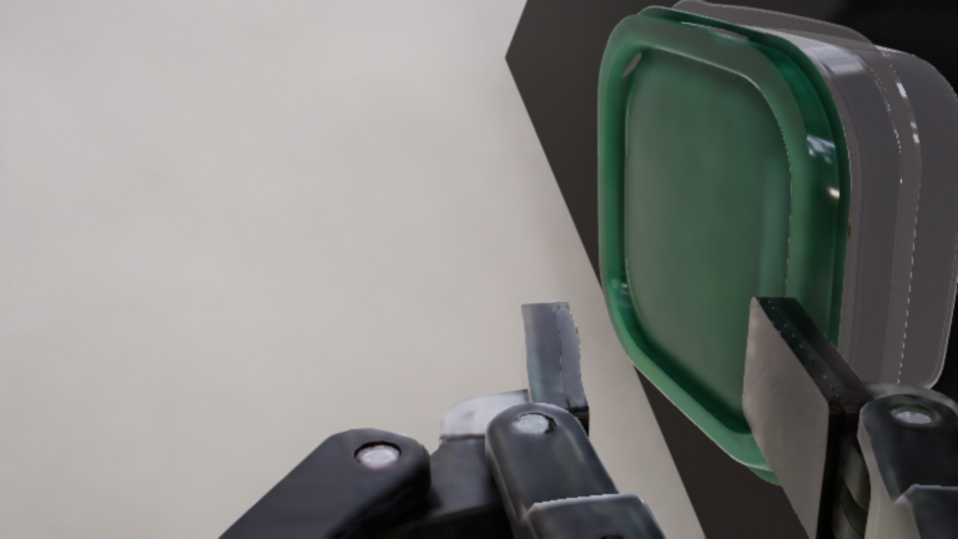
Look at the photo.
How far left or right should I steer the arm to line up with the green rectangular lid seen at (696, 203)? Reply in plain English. The left-right offset of the green rectangular lid seen at (696, 203) with respect to the end effector is 0.016m to the right.
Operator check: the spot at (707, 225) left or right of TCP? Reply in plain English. With respect to the fingers, the spot at (707, 225) is located on the right.
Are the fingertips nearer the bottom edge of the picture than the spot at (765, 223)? Yep.
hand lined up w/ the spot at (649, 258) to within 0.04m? yep
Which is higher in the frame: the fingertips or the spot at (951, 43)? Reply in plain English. The spot at (951, 43) is higher in the frame.
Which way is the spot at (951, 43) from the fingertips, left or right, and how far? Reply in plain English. The TCP must translate sideways to align with the spot at (951, 43), by 0.060m to the right.
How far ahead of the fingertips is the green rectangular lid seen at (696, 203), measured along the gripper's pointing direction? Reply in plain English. To be level with the green rectangular lid seen at (696, 203), the gripper must still advance 0.049m.
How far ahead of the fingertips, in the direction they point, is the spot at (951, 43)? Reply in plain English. The forward offset of the spot at (951, 43) from the gripper's fingertips along the approach axis is 0.043m.
